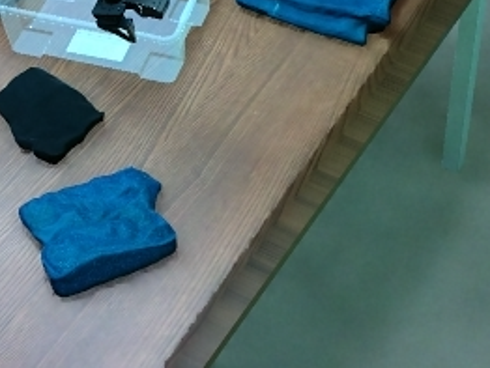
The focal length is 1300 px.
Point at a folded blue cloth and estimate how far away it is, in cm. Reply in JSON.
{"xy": [94, 234], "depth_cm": 221.0}
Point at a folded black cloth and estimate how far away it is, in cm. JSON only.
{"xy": [34, 111], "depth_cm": 243.7}
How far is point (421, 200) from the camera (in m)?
3.258
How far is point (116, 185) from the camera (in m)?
2.288
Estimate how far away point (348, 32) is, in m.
2.556
